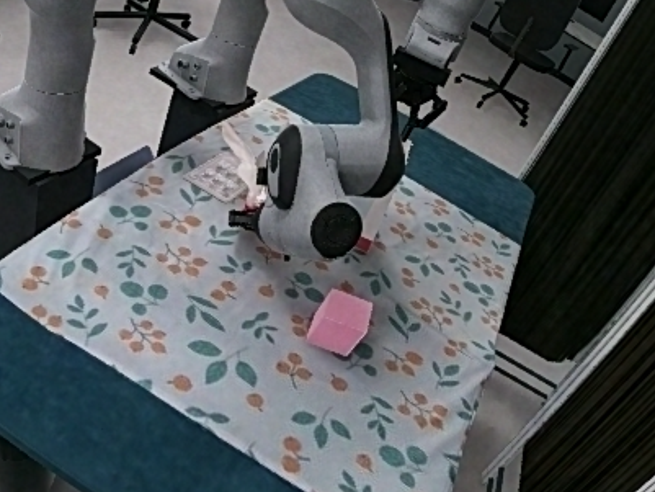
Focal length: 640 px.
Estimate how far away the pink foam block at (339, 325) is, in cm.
94.9
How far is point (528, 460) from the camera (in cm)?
165.1
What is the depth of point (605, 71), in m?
1.585
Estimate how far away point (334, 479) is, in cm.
78.6
